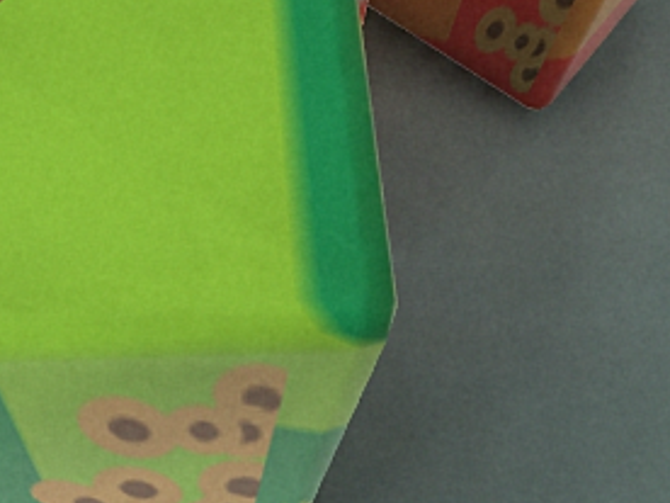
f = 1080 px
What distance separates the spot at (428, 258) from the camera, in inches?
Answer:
7.5 in
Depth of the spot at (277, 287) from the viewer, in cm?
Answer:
6.2 cm
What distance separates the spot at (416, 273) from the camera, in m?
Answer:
0.188 m
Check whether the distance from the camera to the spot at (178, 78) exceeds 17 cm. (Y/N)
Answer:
N
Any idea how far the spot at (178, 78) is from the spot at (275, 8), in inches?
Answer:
0.3 in
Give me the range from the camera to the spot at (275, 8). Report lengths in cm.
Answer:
7.0 cm
